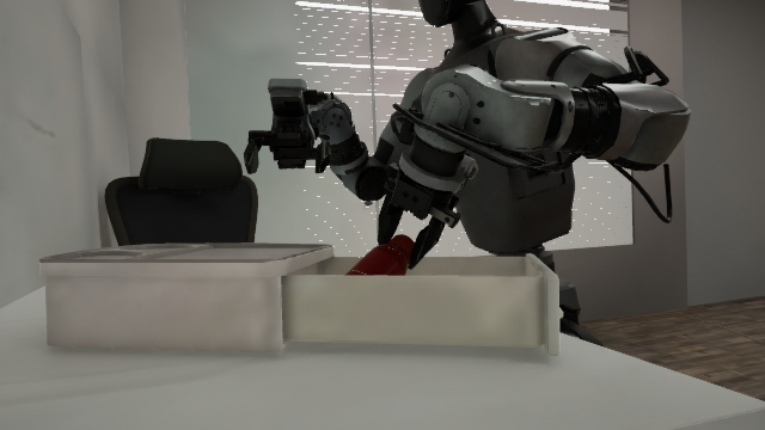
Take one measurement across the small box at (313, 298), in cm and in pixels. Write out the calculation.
Actual span ≈ 46.3 cm
Edge pixels: (45, 294), (559, 302)
Span in the image = √((559 − 45)² + (302 − 294)²) = 514 px
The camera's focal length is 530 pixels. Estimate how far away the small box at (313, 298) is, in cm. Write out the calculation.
Depth = focal length × actual span ÷ span in the image = 530 × 46.3 ÷ 514 = 47.7 cm
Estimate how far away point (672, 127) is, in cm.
46.0
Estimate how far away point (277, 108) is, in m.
0.691
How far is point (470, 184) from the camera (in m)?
0.747
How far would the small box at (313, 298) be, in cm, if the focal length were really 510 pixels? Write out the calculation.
Depth = focal length × actual span ÷ span in the image = 510 × 46.3 ÷ 514 = 45.9 cm
